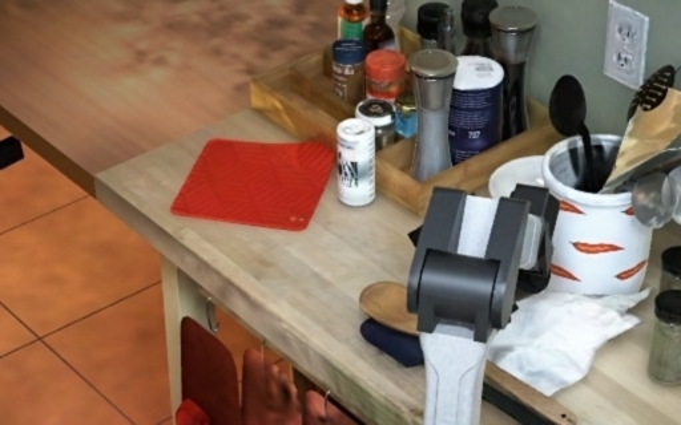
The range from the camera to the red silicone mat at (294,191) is 2.5m.
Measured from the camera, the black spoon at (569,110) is 2.3m away.
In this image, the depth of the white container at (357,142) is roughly 2.4m.
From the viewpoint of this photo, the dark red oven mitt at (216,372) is 2.5m away.
